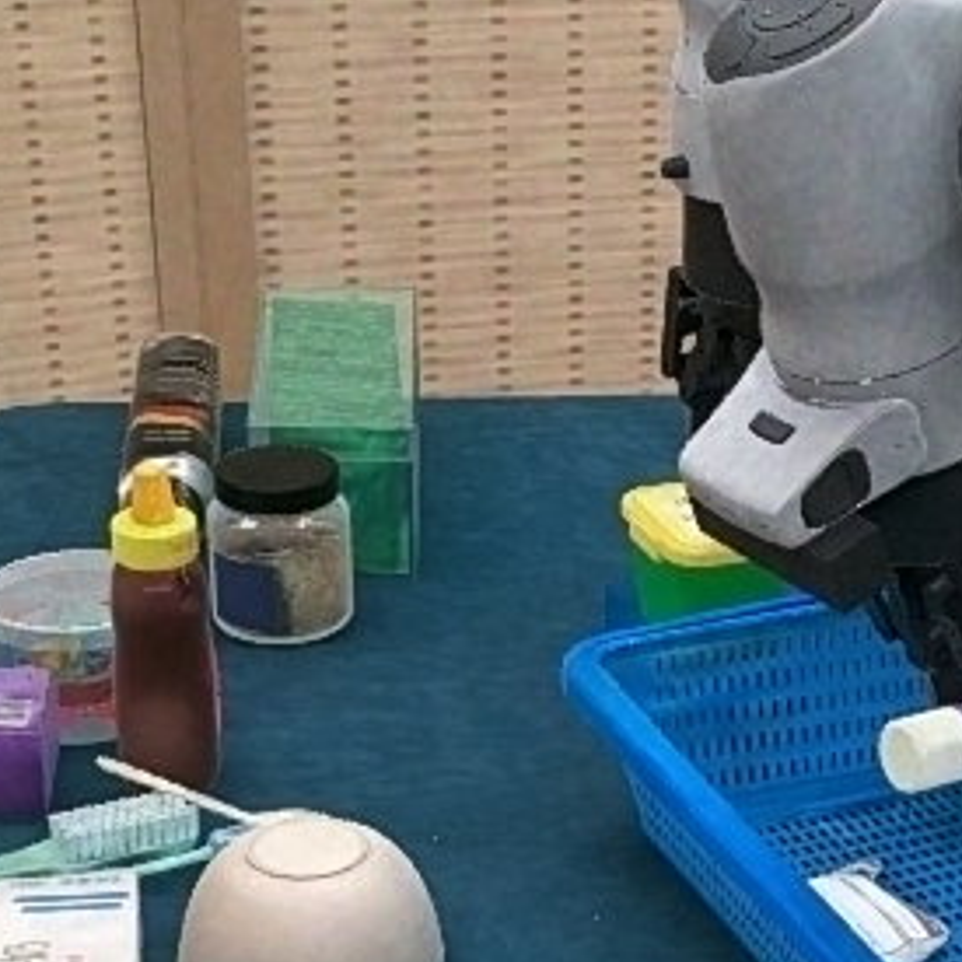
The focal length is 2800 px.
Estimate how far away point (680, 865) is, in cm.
131.8
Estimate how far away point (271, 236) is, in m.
2.197
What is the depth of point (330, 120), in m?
2.172
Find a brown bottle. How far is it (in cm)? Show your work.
Pixel: (169, 641)
Endpoints: (112, 681), (216, 673)
Size in the image = sqrt((216 - 112)^2 + (681 - 673)^2) = 104 px
Real size ≈ 5.0 cm
Distance from the camera = focal length * real size / size in the image = 2800 * 5.0 / 104 = 134.6 cm
